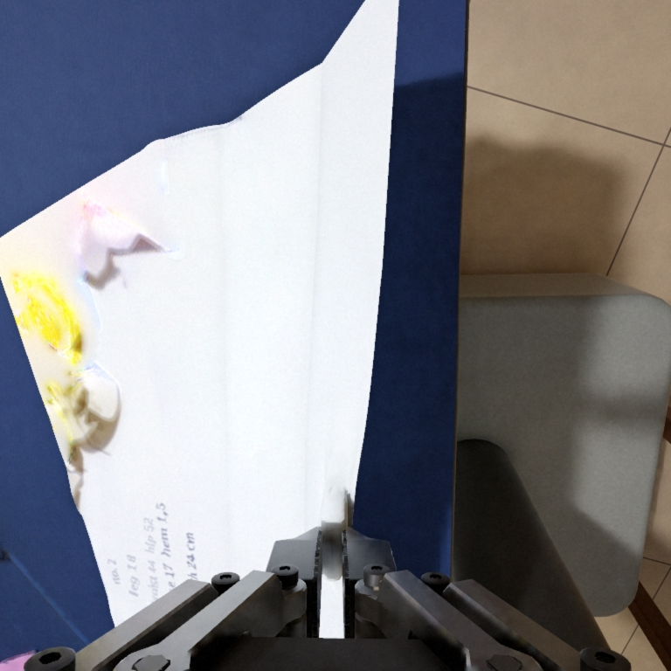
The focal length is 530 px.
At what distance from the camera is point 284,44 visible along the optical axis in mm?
217

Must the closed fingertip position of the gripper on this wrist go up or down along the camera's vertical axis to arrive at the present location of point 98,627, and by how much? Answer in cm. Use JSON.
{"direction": "down", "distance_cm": 10.3}

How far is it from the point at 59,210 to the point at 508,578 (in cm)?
52.0

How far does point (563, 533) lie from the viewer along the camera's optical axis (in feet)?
2.787

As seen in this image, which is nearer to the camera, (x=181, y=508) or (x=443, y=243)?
(x=443, y=243)

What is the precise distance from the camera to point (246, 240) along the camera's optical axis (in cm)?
23.0

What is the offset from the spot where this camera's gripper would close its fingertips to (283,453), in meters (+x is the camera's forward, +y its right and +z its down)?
(0.056, -0.023, -0.016)

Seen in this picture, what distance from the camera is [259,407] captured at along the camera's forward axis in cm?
24.7

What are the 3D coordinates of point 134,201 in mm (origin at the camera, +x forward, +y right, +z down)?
(236, -91, -60)

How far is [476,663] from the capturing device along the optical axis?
0.255 ft

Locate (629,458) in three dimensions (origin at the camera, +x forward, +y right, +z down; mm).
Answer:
(806, 451, 188)

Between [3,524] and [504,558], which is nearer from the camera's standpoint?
[3,524]

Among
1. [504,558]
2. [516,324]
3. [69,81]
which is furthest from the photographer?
[516,324]

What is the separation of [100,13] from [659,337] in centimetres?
78.4

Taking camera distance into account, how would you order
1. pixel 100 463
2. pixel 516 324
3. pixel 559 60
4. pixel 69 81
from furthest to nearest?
pixel 559 60
pixel 516 324
pixel 100 463
pixel 69 81

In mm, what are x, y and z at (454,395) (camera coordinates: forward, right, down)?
(258, 59, 29)

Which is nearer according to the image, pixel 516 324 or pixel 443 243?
pixel 443 243

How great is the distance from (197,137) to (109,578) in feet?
0.804

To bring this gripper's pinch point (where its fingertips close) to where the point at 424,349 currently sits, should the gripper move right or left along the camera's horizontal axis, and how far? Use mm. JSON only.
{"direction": "right", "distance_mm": 44}

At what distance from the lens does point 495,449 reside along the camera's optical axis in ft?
2.589

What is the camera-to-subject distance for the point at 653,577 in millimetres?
1176

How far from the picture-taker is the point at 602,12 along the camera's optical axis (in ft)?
2.838

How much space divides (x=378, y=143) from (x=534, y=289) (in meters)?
0.699

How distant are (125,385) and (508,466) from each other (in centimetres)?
62.4

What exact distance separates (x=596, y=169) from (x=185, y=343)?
3.012 ft

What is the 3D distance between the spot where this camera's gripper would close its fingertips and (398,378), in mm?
92

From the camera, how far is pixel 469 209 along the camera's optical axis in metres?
0.965
